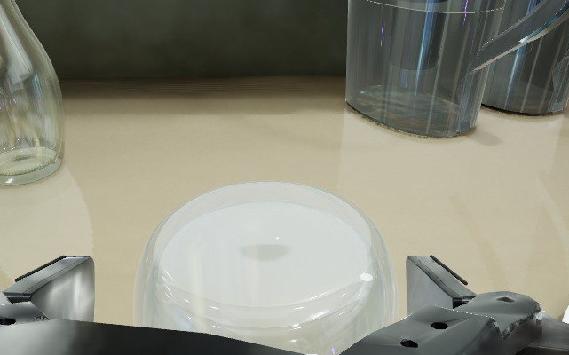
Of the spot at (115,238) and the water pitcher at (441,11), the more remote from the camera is the water pitcher at (441,11).
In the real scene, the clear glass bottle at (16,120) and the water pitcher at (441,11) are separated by 33.8 centimeters, point to point.
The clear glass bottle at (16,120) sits 36.0 centimeters from the camera.
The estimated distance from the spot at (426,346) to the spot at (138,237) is 29.4 centimeters.
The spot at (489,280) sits 29.7 centimeters from the camera.
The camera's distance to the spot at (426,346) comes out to 6.5 centimeters.
